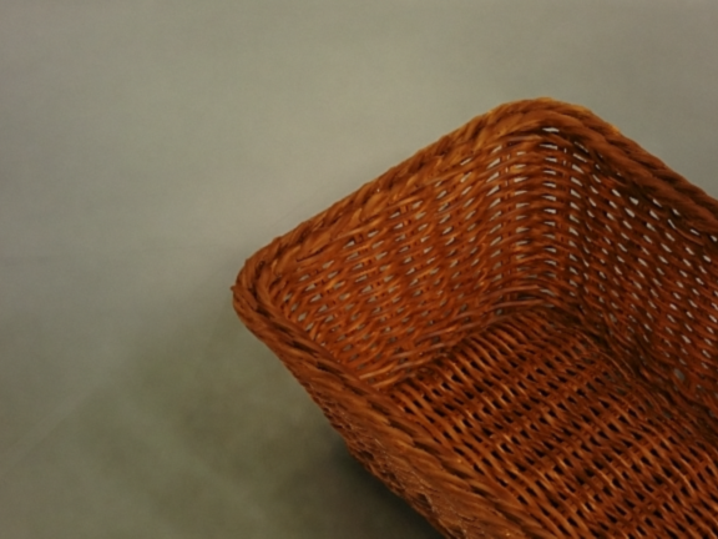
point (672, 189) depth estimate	1.33 meters
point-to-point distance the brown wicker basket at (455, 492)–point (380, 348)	0.16 meters
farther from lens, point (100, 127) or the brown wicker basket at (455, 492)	point (100, 127)
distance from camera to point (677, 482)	1.31 meters
